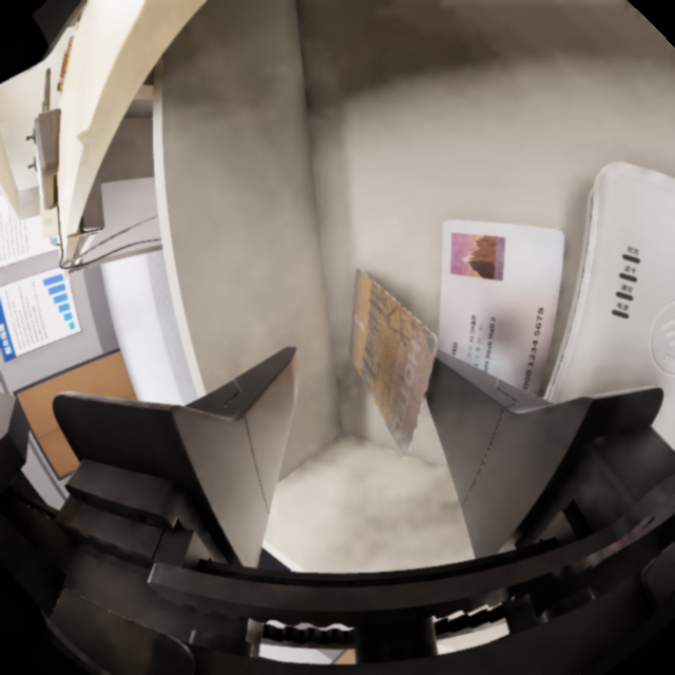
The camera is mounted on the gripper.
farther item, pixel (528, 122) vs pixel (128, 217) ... Pixel (128, 217)
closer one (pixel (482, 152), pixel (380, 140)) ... Pixel (482, 152)
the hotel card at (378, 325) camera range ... 136 millimetres
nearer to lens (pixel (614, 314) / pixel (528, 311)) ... Pixel (614, 314)
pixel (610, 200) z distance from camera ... 60 millimetres
